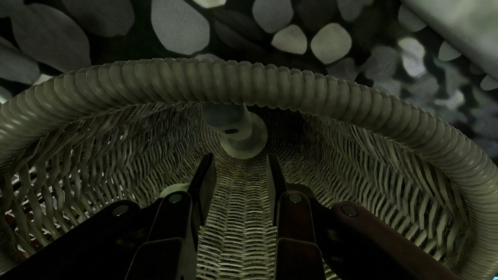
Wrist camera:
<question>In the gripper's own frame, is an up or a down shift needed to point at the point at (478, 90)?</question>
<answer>The gripper should go up.</answer>
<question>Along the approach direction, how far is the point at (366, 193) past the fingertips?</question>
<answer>3.7 centimetres forward.</answer>
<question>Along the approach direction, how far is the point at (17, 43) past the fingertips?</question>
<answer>19.6 centimetres forward.</answer>
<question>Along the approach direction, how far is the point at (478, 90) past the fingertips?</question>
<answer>20.2 centimetres forward.</answer>
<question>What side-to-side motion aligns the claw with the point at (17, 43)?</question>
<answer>I'd say 33.5 centimetres left.</answer>
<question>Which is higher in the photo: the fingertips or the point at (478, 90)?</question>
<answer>In the photo, the point at (478, 90) appears higher than the fingertips.</answer>
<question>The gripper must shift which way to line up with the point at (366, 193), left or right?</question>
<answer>The answer is right.</answer>
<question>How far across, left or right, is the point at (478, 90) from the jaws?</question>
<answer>My estimate is 38.4 centimetres right.</answer>
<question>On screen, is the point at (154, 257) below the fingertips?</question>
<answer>Yes.</answer>
